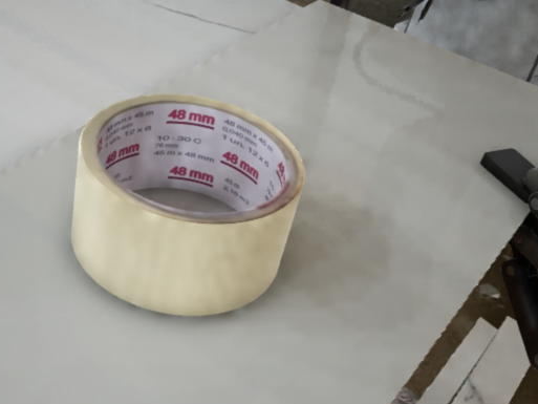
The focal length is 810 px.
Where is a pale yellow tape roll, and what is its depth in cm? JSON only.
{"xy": [150, 271], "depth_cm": 30.8}
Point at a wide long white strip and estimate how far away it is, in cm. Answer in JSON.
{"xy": [510, 358], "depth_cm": 73.6}
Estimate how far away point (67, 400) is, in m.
0.283
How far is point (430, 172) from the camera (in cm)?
42.5
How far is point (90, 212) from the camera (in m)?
0.314
